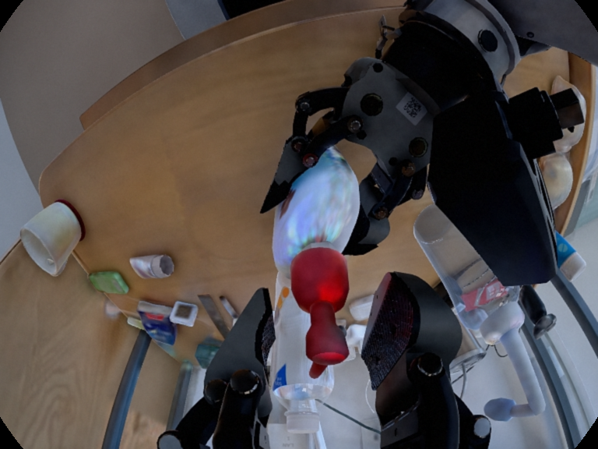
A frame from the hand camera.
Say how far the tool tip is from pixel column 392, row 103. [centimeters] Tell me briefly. It measures 10.5 centimeters.
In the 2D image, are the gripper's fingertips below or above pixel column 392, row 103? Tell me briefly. The gripper's fingertips appear below pixel column 392, row 103 in the 2D image.
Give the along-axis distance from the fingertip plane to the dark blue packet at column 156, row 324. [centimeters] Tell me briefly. I'd say 14.3 centimeters.
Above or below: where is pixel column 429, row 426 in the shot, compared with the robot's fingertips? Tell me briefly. Pixel column 429, row 426 appears below the robot's fingertips in the shot.
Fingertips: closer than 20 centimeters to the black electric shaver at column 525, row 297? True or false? false
